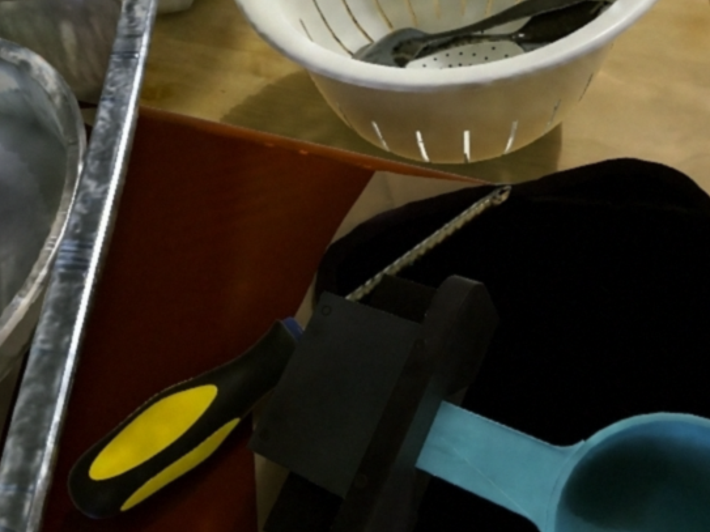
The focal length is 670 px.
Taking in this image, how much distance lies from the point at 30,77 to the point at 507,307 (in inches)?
9.05

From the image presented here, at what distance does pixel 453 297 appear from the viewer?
0.20 m

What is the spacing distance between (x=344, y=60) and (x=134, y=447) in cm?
21.3

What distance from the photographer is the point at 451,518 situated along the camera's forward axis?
222mm

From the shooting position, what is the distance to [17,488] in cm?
19.3

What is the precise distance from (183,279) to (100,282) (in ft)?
0.12

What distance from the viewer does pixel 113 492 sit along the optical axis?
23.1 cm

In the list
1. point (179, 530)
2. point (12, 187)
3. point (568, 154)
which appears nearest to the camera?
point (179, 530)

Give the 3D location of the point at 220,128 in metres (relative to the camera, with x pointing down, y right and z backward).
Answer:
(-0.069, -0.067, -0.338)

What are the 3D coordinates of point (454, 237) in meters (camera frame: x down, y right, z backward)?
(-0.012, 0.040, -0.267)

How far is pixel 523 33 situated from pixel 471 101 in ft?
0.41

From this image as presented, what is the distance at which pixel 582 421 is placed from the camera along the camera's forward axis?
228 millimetres

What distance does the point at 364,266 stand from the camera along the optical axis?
0.27 meters

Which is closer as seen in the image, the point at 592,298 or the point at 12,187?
the point at 592,298

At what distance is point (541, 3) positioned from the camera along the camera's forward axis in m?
0.44

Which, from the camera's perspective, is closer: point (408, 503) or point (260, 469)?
point (408, 503)

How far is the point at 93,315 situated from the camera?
0.29m

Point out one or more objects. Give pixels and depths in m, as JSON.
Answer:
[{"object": "screwdriver", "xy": [187, 429], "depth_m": 0.234}, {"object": "spoon", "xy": [395, 45], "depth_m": 0.474}, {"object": "light blue measuring cup", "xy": [611, 492], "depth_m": 0.212}]
